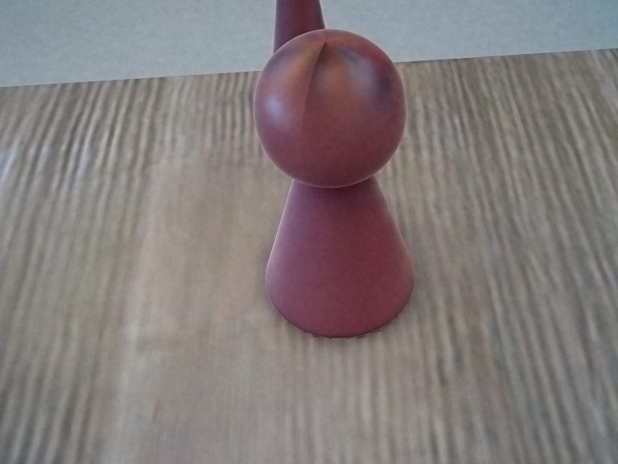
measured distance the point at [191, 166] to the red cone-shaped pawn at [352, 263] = 8 centimeters
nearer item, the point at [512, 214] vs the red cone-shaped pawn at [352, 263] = the red cone-shaped pawn at [352, 263]
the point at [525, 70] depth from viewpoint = 24 centimeters
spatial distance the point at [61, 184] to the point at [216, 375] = 9 centimeters
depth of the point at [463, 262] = 19 centimeters
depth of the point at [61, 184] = 22 centimeters
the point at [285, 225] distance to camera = 17 centimeters
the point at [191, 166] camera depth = 22 centimeters
